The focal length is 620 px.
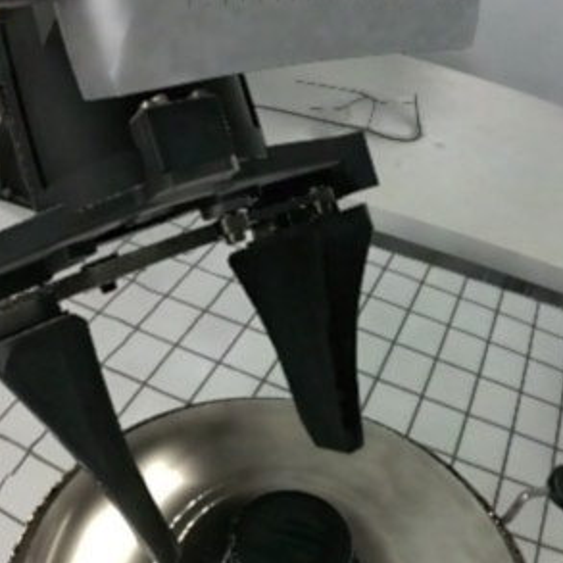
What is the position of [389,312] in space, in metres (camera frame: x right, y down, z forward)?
(0.097, 0.027, 0.550)

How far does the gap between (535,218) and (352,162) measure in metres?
0.61

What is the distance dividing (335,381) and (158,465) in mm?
90

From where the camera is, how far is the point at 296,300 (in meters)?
0.18

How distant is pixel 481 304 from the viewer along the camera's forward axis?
0.57 meters

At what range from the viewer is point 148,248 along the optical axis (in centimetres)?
16.1

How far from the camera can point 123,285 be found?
0.54m

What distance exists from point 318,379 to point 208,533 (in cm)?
6.9

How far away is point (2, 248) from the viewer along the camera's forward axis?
0.13 metres

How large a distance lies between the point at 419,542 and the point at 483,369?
1.073ft

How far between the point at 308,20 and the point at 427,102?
0.94 meters

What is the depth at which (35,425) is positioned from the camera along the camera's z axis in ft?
1.38

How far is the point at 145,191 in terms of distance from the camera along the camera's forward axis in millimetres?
132

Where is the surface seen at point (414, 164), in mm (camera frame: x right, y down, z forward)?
(170, -156, 788)

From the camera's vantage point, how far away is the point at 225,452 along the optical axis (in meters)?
0.23

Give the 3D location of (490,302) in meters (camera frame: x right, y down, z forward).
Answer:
(0.204, 0.019, 0.578)

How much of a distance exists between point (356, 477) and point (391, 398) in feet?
0.83

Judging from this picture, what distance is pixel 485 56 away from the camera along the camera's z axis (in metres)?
1.14
